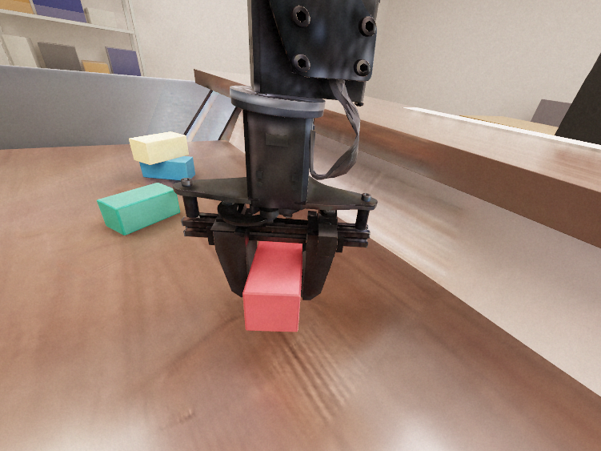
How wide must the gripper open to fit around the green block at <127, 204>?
Somewhere near 4.1 cm.

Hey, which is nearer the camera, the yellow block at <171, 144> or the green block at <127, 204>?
The green block is nearer the lens.

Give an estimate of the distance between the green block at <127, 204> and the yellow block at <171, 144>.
It comes to 14.3 cm.

